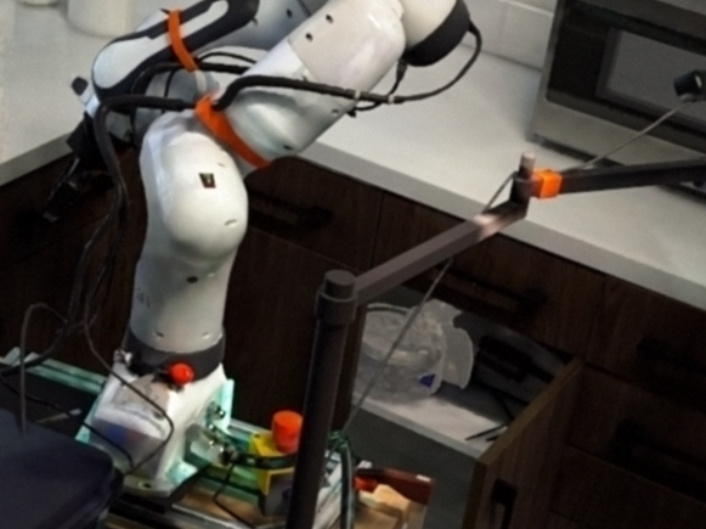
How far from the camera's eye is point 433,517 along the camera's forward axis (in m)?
3.232

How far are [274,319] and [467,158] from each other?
44.4 centimetres

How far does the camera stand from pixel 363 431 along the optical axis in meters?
3.453

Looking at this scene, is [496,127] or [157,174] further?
[496,127]

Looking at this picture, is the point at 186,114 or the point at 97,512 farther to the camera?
the point at 186,114

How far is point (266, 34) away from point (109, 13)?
977mm

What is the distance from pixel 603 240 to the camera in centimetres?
264.9

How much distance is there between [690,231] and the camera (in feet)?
8.925

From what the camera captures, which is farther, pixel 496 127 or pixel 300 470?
pixel 496 127

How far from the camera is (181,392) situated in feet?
6.799

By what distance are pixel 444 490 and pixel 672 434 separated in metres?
0.722

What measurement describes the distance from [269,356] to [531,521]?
559 mm

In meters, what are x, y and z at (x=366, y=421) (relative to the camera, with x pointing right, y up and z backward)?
(0.027, -0.312, -3.485)

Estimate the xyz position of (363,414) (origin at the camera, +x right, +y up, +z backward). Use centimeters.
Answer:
(2.2, -29.9, -350.7)

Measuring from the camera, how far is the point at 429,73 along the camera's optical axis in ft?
10.314

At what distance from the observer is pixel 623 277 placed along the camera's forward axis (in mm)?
2627

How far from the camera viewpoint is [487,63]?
10.588ft
